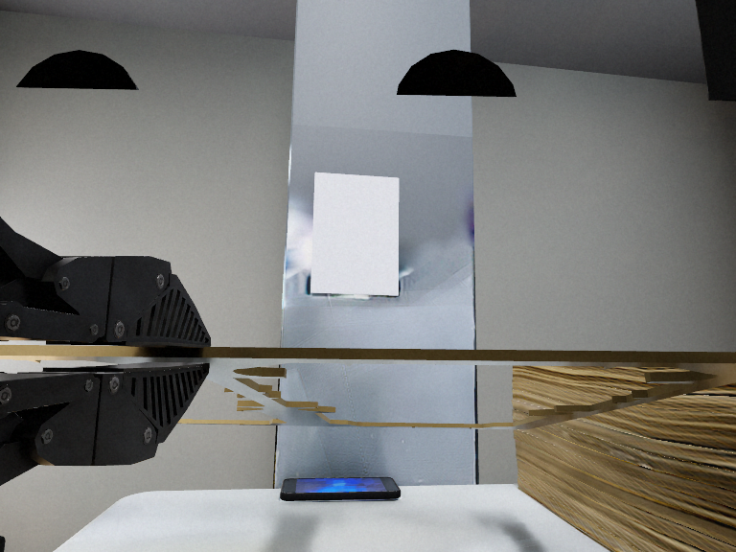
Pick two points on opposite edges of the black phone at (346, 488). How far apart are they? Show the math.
Actual size: about 16.9 cm
Edge pixels: (280, 490), (398, 487)
Apparent size = sqrt((398 - 280)^2 + (490 - 487)^2) = 118 px
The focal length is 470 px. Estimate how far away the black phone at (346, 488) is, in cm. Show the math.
Depth = focal length * actual size / apparent size = 470 * 16.9 / 118 = 67.3 cm
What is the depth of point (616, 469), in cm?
49.5
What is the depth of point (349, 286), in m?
0.782
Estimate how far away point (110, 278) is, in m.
0.131
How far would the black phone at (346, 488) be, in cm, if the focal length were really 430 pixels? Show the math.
Depth = focal length * actual size / apparent size = 430 * 16.9 / 118 = 61.6 cm
